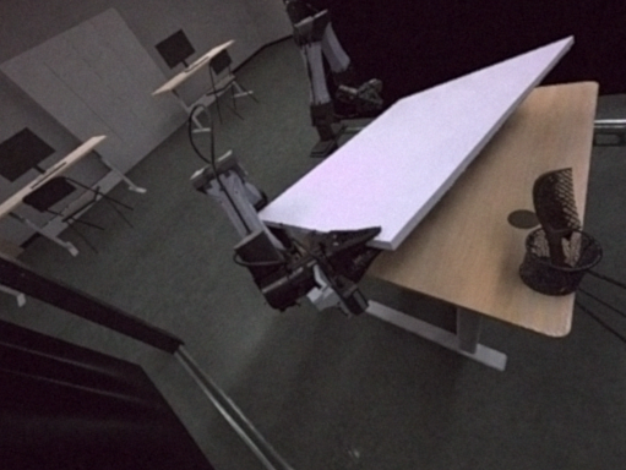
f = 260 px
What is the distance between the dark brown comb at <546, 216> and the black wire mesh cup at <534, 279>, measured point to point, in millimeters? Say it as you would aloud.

one hundred sixteen millimetres

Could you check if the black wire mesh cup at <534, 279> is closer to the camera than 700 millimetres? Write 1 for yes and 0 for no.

1

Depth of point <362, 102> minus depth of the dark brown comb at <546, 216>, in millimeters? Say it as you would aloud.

five hundred eighty-nine millimetres

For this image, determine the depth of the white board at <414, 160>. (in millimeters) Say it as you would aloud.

five hundred twenty-five millimetres

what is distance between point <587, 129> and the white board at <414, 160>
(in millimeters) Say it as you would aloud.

five hundred twenty-eight millimetres

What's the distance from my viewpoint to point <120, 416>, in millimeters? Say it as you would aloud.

nine hundred twenty-seven millimetres

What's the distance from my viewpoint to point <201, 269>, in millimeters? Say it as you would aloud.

one thousand eight hundred seventy-two millimetres

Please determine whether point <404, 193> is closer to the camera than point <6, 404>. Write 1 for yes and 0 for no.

1

